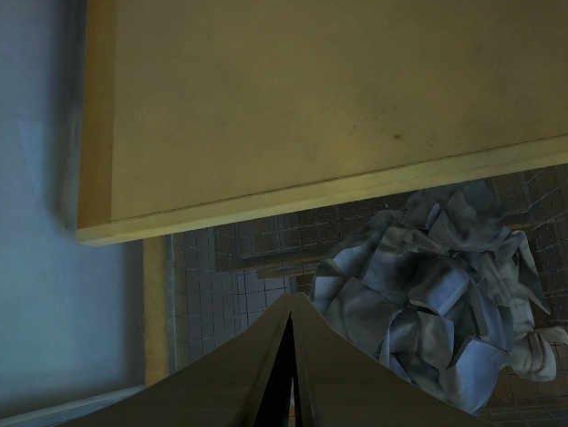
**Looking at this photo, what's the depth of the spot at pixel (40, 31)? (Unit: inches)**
22.5 inches or so.

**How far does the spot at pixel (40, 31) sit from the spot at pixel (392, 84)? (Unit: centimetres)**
Around 45.5 centimetres, point to point.

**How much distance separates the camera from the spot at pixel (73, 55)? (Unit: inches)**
Around 24.5 inches.

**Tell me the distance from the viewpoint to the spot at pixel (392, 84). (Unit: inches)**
It's roughly 17.1 inches from the lens.

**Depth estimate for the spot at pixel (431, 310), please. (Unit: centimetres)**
Roughly 50.6 centimetres.

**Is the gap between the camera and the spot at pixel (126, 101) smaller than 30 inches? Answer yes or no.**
Yes

